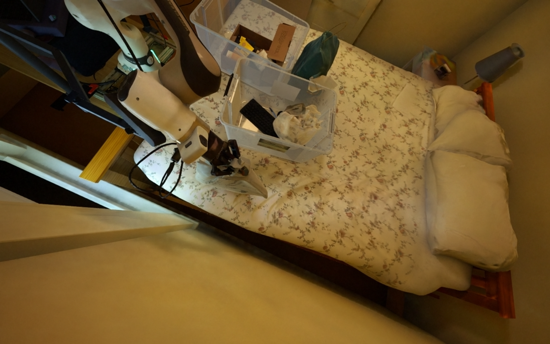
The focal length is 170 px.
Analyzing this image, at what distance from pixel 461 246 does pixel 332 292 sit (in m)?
0.747

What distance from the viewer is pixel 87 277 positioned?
242mm

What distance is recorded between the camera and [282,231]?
901mm

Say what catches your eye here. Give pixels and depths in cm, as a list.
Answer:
- container [259, 82]: 96.8 cm
- brown cardboard box [279, 42]: 95.2 cm
- crumpled cream bag [299, 119]: 89.6 cm
- dark green bag [311, 62]: 87.7 cm

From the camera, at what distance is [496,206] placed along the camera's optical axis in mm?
964

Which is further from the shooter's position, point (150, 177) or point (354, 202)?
point (354, 202)

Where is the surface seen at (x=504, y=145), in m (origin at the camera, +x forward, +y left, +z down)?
(1.106, -1.465, -0.169)

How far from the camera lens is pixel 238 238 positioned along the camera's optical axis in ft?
5.134

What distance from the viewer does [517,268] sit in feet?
3.353

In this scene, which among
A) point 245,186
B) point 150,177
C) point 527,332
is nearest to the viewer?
point 245,186

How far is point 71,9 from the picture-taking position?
0.589 m

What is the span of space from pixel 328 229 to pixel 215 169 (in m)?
0.693

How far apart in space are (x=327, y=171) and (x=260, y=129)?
0.482 meters

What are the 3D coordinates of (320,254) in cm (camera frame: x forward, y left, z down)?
(117.8, -31.2, 56.3)

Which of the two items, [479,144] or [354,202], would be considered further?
[479,144]

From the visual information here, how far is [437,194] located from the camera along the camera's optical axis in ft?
3.520

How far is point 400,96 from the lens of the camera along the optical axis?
1319 mm

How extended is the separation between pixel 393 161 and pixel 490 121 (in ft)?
2.426
